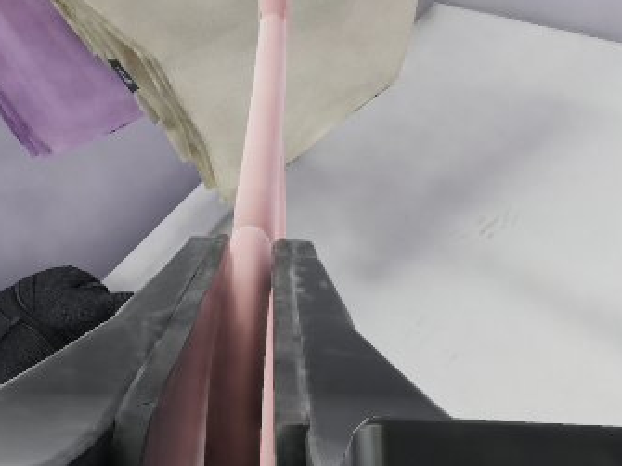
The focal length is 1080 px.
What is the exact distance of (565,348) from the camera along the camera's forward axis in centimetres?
59.8

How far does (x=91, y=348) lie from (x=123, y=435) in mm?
18

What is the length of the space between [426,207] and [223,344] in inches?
24.56

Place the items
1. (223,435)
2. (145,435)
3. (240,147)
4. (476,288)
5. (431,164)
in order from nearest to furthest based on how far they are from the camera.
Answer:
(145,435) → (223,435) → (240,147) → (476,288) → (431,164)

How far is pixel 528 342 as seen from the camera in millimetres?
613

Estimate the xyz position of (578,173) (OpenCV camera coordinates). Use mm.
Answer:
(172, -38, 694)

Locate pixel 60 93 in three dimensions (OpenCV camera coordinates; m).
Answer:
(-0.158, -0.088, 0.677)

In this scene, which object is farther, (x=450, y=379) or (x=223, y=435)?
(x=450, y=379)

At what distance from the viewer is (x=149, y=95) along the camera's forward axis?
627 millimetres

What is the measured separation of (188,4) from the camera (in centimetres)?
58.4

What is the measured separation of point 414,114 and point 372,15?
0.198m

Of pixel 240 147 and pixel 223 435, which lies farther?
pixel 240 147

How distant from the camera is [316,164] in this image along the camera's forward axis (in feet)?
2.748

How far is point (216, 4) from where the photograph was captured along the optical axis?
594 millimetres

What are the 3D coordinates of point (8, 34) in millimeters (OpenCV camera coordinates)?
(-181, -119, 642)

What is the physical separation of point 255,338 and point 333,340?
0.074 feet

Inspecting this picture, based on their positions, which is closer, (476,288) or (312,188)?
(476,288)

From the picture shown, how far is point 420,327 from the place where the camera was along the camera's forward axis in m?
0.661

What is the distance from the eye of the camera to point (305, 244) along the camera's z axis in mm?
144

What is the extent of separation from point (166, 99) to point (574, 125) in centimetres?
28.7

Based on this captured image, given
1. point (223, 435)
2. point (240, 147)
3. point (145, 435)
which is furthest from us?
point (240, 147)

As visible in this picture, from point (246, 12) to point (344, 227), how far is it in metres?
0.210

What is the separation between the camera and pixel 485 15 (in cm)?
87.9
